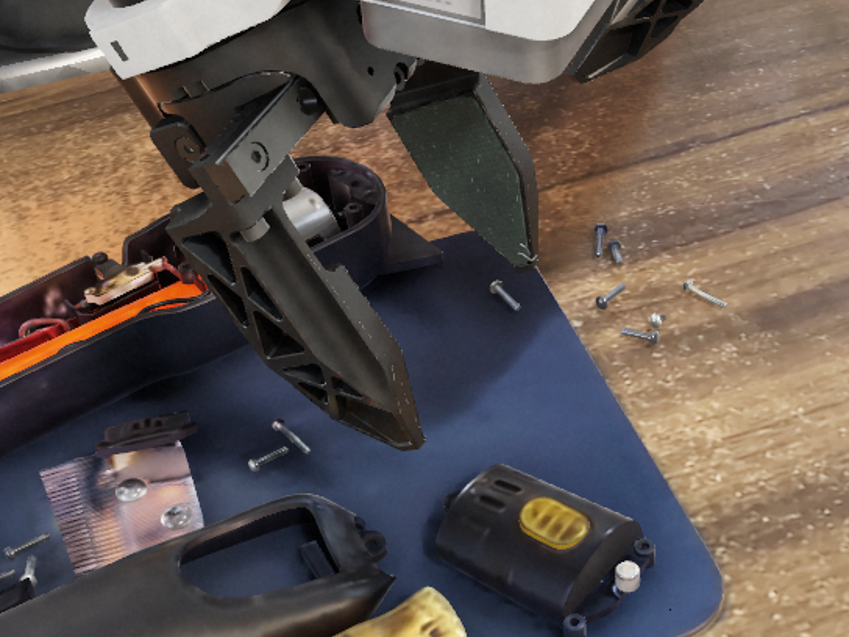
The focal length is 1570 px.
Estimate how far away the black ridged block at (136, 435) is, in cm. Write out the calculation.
Physical size ≈ 2.9 cm
Edge pixels: (96, 443), (196, 424)
Size in pixels = √((196 − 96)² + (443 − 424)²) = 102 px
Depth = focal length × physical size / size in pixels = 1570 × 2.9 / 102 = 44.6 cm
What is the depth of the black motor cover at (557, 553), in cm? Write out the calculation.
Physical size ≈ 5.2 cm
Edge pixels: (461, 490), (624, 596)
Size in pixels = √((624 − 461)² + (596 − 490)²) = 194 px
Depth = focal length × physical size / size in pixels = 1570 × 5.2 / 194 = 42.1 cm
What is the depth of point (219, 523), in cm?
40.2
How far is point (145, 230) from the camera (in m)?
0.476
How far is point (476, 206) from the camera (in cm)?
40.3
